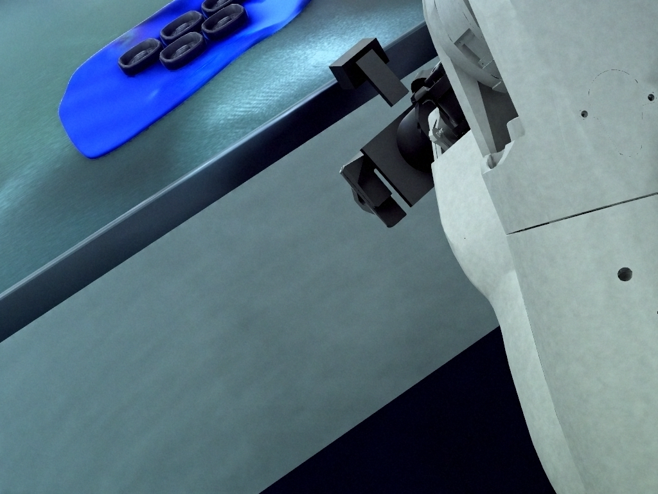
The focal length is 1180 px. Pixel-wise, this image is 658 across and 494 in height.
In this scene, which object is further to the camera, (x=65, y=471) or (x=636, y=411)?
(x=65, y=471)

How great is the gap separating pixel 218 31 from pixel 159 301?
101.1 centimetres

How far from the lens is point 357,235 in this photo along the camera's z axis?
2.112 m

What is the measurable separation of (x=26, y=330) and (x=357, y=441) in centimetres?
75.7

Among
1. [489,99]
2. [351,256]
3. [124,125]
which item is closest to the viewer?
[489,99]

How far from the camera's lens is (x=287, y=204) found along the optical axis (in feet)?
7.329

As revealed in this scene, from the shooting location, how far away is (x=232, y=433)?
1878mm

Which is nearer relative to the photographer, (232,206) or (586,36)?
(586,36)

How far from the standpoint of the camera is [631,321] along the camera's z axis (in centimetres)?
62.1

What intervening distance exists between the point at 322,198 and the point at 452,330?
0.450 m

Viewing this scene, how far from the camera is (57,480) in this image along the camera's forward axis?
1.924m

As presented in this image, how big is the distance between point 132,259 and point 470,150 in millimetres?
1495

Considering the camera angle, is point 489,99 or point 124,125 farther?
point 124,125

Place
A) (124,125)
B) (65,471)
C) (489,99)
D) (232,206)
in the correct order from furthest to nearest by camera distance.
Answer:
(232,206)
(65,471)
(124,125)
(489,99)

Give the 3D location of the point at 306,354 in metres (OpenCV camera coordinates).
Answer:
(-0.037, 0.176, 1.948)

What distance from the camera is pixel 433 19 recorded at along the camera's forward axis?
69.9 centimetres

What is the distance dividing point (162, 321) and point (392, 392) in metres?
0.493

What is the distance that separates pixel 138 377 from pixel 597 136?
1.512m

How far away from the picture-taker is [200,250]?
2.218 m

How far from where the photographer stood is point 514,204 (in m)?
0.654

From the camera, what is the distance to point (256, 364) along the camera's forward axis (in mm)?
1967

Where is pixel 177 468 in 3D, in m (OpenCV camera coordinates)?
(-0.240, 0.349, 1.862)

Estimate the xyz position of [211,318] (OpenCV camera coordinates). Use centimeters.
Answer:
(-20.7, 12.6, 207.9)
